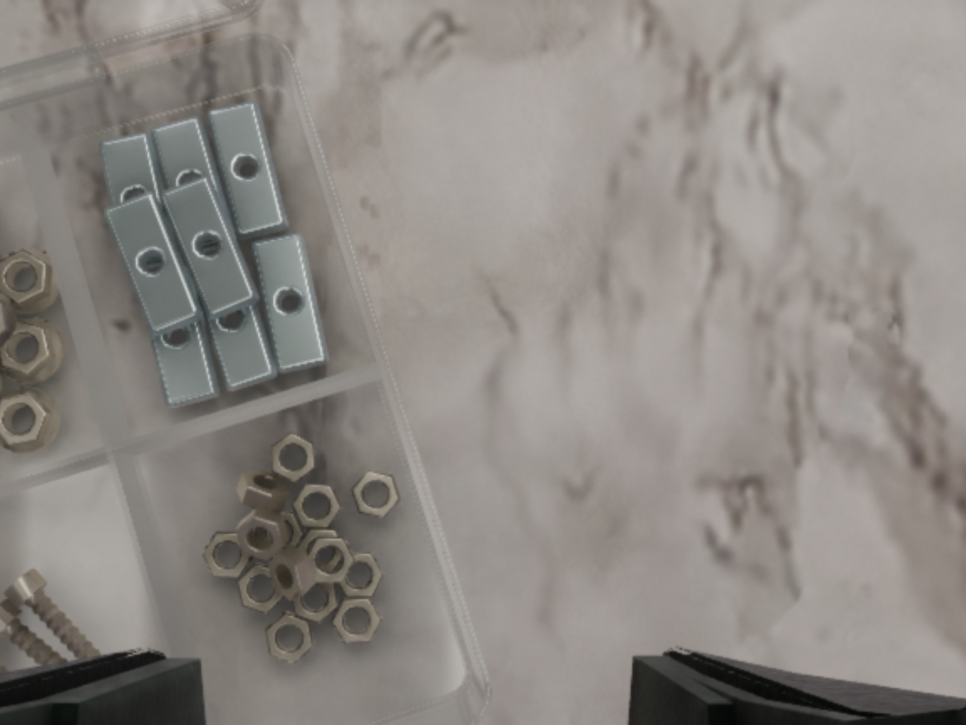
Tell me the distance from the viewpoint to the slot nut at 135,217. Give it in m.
0.204 metres
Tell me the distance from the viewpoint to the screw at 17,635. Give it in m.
0.198 metres
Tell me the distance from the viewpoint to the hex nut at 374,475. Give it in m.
0.206 metres
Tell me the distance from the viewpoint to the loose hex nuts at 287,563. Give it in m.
0.196 metres
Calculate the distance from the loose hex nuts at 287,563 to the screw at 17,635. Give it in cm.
4.9 centimetres
